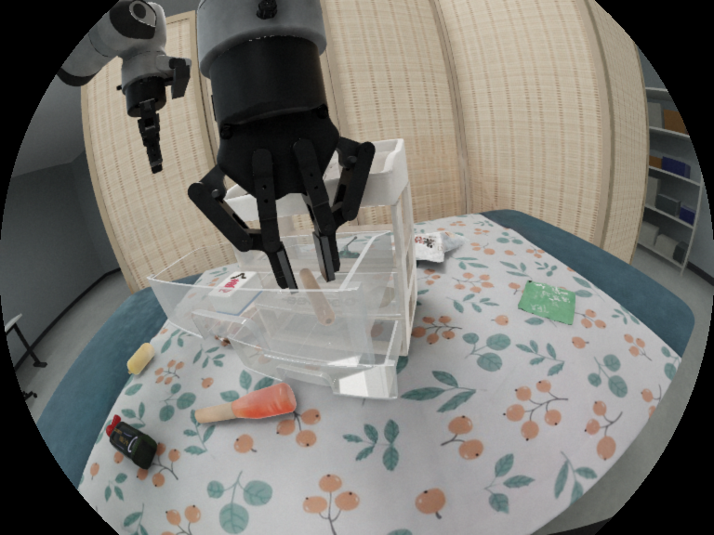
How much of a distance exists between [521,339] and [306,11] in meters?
0.389

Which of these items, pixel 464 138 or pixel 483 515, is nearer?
pixel 483 515

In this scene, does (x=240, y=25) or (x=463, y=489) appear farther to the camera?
(x=463, y=489)

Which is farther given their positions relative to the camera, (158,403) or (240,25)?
(158,403)

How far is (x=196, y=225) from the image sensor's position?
0.725 metres

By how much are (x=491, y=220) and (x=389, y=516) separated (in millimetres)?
742

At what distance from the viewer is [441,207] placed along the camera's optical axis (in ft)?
2.754

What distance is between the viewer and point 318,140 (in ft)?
0.478

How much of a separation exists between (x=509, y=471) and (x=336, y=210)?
0.879 feet

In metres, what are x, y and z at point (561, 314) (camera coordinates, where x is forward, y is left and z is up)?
(0.275, -0.304, -0.070)

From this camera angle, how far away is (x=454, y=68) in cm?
69.7

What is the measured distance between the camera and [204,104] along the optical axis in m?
0.597

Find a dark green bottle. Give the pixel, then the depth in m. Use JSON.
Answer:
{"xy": [147, 447], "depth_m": 0.157}

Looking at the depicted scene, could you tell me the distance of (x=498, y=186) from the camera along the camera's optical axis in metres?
0.823

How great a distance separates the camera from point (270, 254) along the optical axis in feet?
0.546

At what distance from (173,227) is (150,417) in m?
0.676

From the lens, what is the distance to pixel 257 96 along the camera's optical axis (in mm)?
100

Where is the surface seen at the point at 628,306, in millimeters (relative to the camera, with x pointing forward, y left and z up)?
(234, -466, -68)

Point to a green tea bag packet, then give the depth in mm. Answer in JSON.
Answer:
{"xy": [537, 305], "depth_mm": 307}
